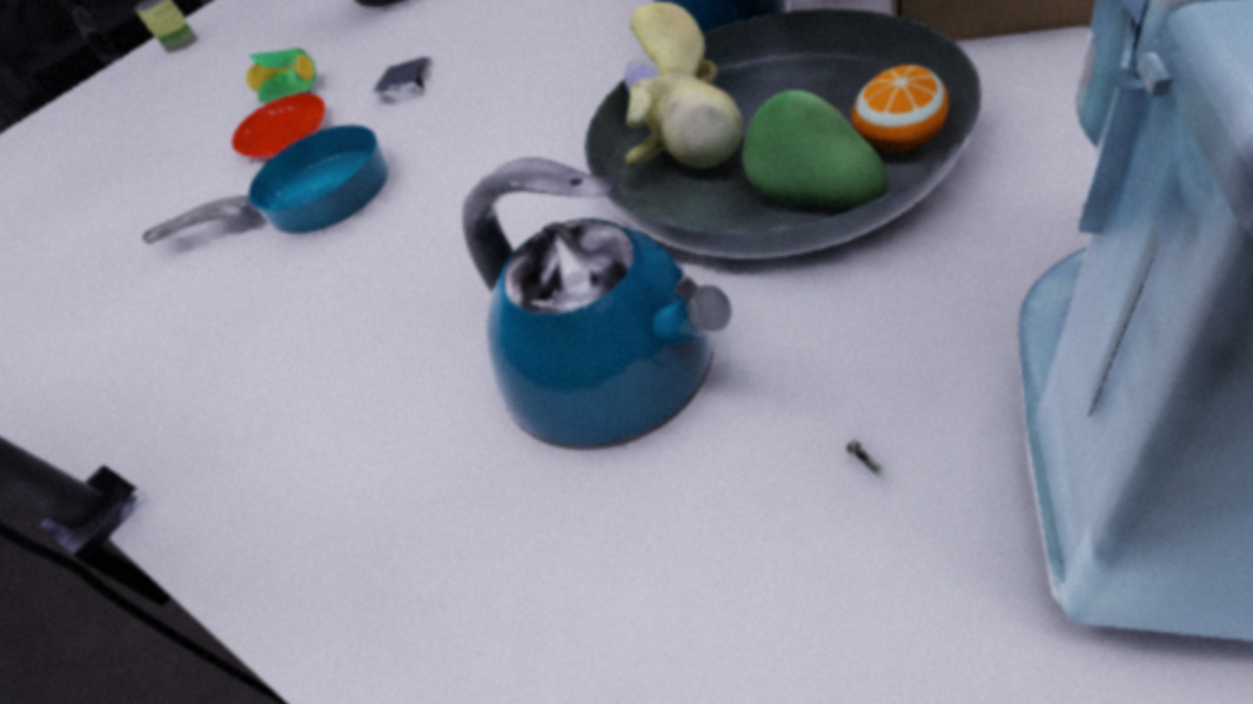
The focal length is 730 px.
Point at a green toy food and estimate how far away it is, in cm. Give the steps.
Location: (810, 148)
Edge pixels: (744, 142), (876, 154)
Span in pixels = √((876 - 744)² + (154 - 142)²) = 133 px
Actual span ≈ 7.5 cm
Depth = focal length · actual span / span in pixels = 730 · 7.5 / 133 = 41.2 cm
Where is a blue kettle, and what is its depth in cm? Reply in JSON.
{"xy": [585, 377], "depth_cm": 34.2}
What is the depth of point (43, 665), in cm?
130.1
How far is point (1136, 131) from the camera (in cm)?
17.6
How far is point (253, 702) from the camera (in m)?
1.155
